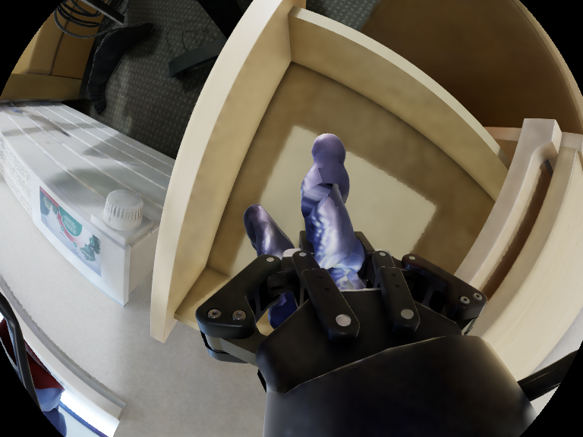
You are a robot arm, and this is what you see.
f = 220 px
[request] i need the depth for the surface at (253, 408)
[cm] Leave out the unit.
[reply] 23.5
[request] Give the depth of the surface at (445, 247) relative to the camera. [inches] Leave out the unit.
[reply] 11.4
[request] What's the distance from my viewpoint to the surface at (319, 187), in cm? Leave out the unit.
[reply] 13.3
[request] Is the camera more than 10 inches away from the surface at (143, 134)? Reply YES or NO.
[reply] YES
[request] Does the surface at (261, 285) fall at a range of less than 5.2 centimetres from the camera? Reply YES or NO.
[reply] NO
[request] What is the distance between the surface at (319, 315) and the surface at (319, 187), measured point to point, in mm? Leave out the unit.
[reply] 81
